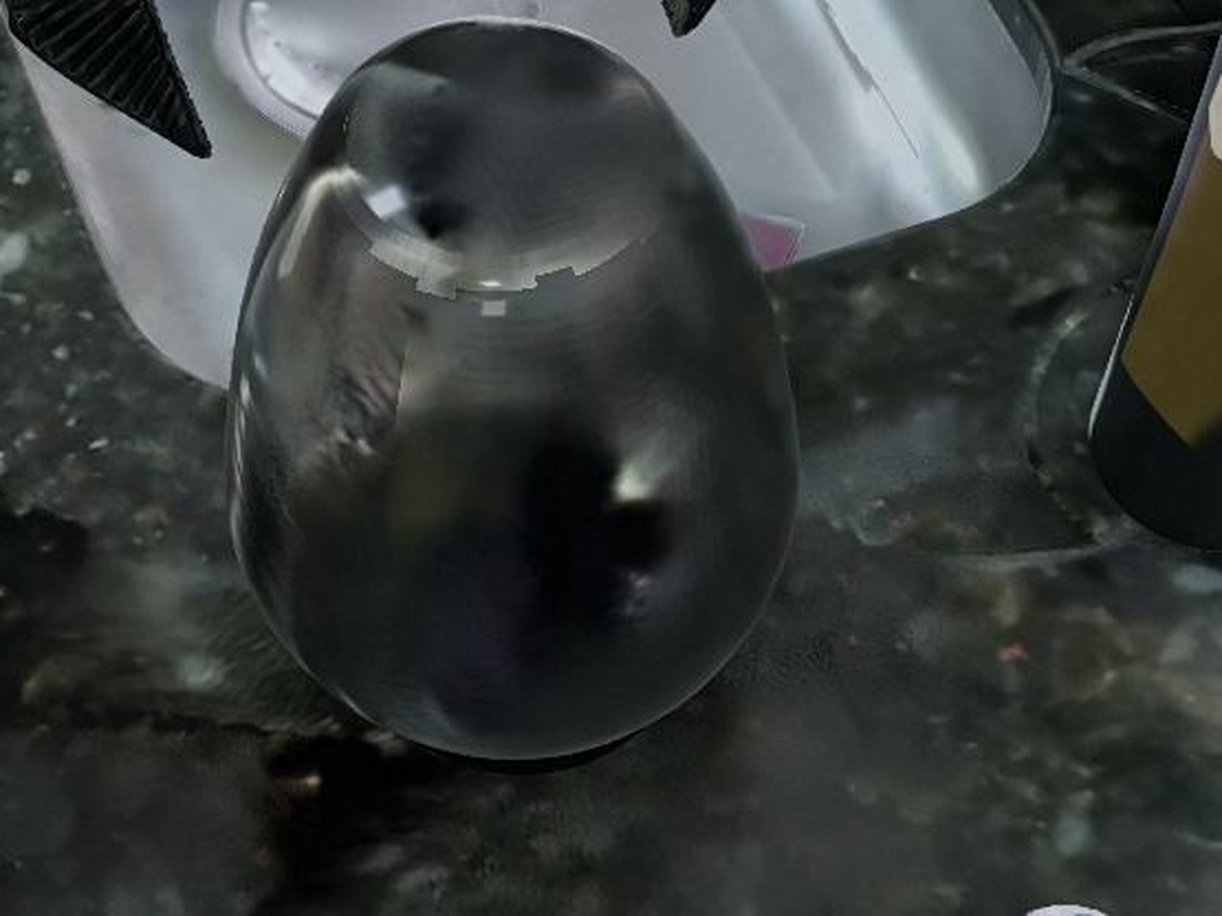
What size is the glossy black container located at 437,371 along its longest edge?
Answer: Roughly 18.3cm
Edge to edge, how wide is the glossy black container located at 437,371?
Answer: Roughly 12.8cm
